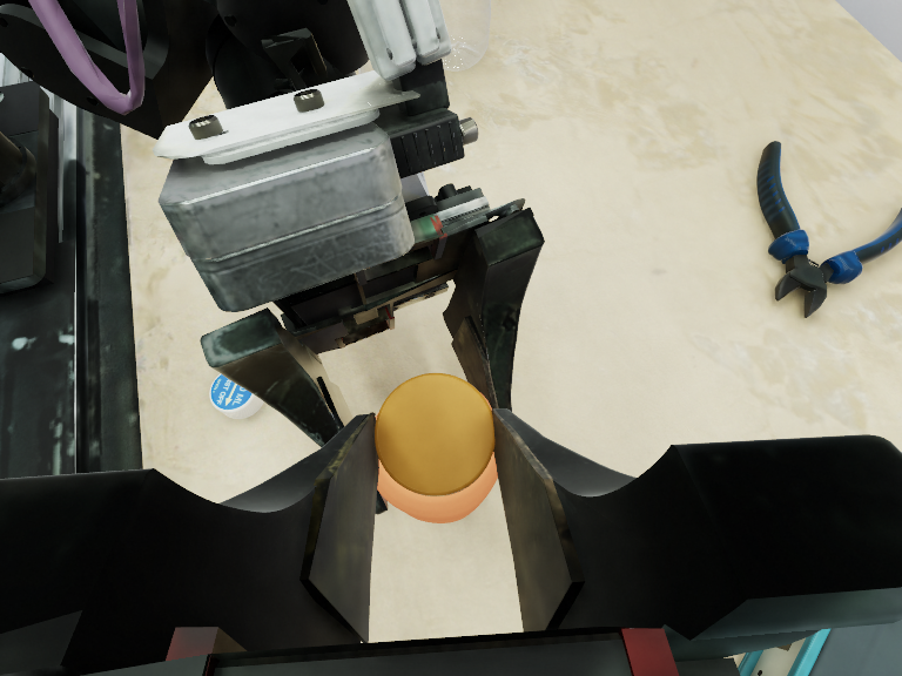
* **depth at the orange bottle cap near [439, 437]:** 14.8 cm
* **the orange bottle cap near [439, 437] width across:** 3.8 cm
